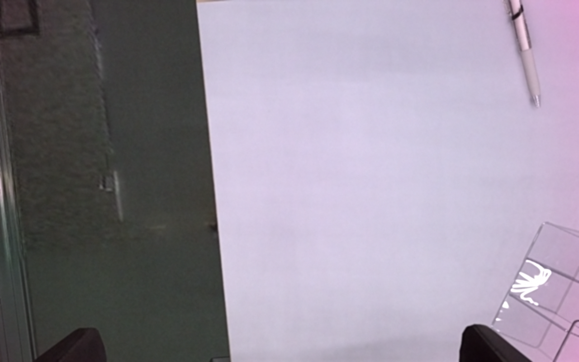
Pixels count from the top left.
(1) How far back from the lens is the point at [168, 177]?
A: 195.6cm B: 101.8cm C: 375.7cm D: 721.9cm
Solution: B: 101.8cm
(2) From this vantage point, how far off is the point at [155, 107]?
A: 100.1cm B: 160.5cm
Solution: A: 100.1cm
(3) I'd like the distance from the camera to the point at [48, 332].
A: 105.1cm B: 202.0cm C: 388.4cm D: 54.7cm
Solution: A: 105.1cm
